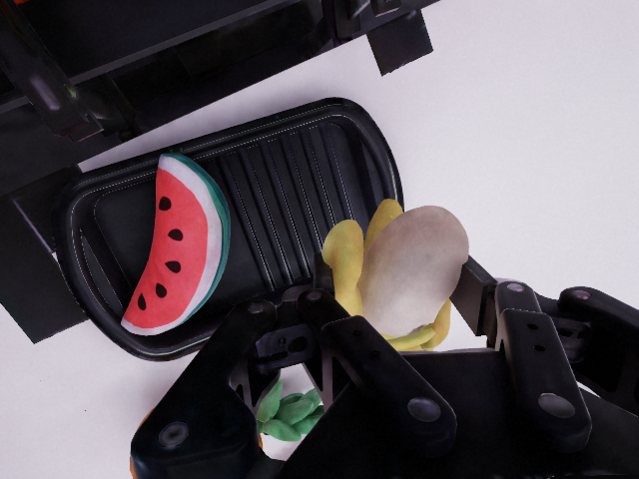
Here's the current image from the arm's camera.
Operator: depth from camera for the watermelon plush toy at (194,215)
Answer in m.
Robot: About 0.245 meters.
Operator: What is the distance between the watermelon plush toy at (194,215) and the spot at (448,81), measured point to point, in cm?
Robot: Roughly 23.9 centimeters.
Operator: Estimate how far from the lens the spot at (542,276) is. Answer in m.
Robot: Estimated at 0.399 meters.
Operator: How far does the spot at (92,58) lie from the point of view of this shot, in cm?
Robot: It's about 22.2 centimeters away.
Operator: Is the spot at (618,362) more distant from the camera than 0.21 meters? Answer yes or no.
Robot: no
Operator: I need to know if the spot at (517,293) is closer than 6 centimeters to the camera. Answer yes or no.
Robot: no
